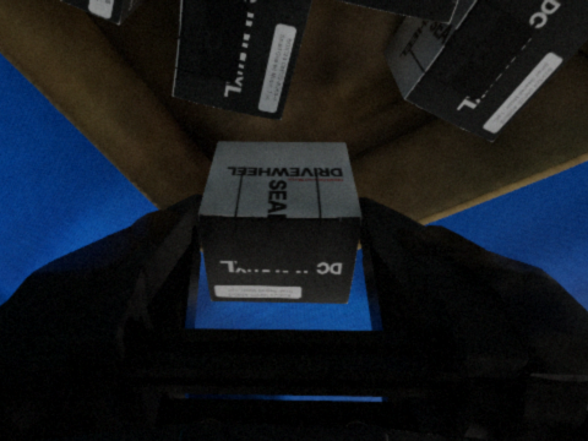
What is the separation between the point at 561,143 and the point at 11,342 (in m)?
0.21

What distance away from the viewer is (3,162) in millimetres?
261

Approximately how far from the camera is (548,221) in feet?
0.97

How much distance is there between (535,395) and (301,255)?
0.09 m

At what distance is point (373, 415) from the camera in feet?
0.36

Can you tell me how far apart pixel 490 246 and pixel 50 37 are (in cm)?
29.8

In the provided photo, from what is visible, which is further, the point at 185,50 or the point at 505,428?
the point at 185,50

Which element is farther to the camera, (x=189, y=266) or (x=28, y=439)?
(x=189, y=266)

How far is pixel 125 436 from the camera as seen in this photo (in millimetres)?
61

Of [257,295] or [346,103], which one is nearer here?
[257,295]

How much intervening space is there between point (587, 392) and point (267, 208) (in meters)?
0.10

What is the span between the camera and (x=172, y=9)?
20.1 centimetres

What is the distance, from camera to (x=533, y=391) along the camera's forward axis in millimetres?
77

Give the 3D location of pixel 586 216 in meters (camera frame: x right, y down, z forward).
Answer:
(0.197, -0.003, 0.293)

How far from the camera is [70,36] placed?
18.4 centimetres

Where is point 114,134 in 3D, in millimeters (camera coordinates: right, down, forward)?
(-81, -39, 185)

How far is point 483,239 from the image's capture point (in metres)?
0.31
